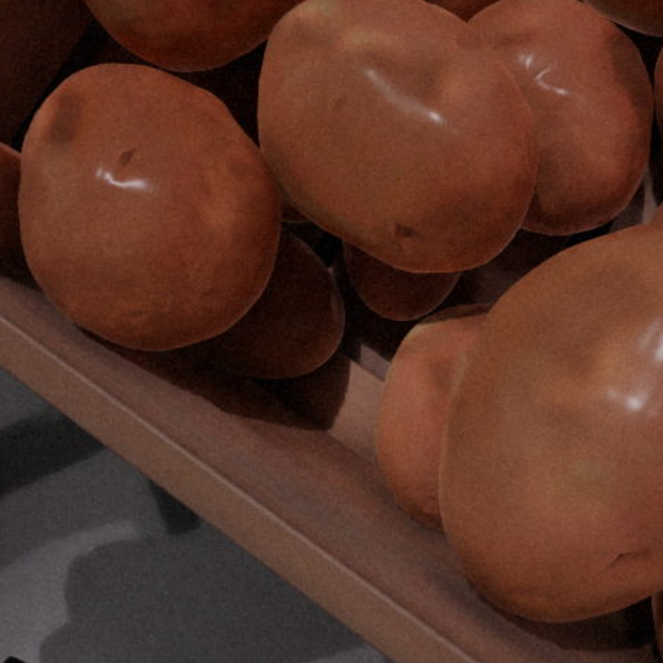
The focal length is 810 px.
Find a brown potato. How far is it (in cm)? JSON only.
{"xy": [163, 233], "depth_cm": 16.3}
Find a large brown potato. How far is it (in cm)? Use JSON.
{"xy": [604, 510], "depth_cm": 13.7}
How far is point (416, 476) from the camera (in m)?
0.201
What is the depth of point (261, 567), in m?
0.623
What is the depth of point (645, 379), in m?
0.135
